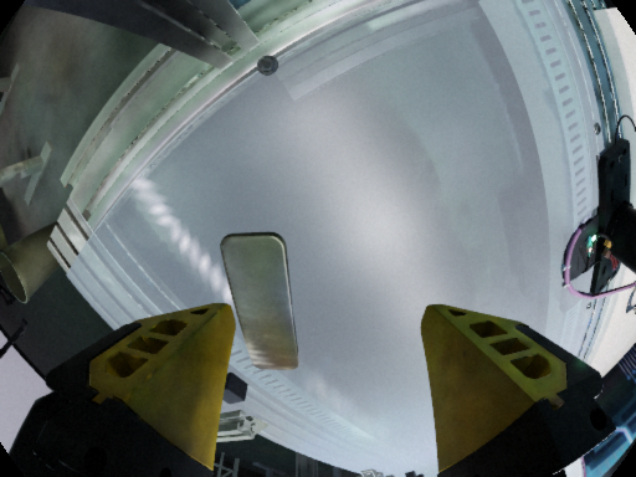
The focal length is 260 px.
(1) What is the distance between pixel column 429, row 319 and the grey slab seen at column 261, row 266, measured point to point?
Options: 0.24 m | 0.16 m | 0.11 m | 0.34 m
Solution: 0.11 m
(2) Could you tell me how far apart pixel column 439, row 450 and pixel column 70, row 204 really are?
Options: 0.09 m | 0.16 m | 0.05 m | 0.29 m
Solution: 0.29 m
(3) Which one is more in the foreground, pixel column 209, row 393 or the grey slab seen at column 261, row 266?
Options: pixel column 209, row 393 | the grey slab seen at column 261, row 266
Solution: pixel column 209, row 393
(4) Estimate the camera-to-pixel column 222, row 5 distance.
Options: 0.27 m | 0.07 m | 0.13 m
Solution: 0.07 m
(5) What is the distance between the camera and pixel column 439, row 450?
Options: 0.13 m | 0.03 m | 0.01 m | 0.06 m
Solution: 0.06 m
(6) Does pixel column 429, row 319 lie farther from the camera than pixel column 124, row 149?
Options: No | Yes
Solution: No
